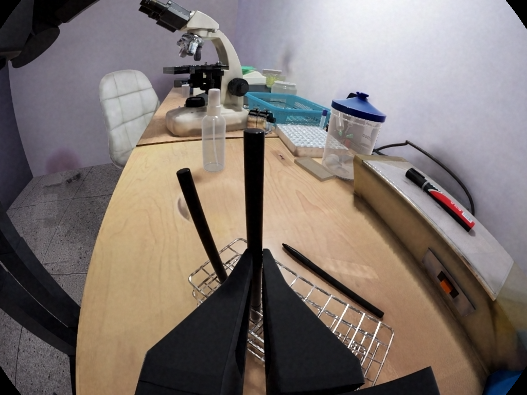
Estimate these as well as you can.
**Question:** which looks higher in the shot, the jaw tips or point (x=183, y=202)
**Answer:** Point (x=183, y=202).

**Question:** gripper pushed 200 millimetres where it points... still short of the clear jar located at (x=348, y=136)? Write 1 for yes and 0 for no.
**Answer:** 1

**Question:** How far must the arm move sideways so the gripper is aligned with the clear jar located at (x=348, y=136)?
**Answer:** Right by 155 millimetres.

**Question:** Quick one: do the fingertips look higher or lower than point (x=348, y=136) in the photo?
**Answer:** Lower.

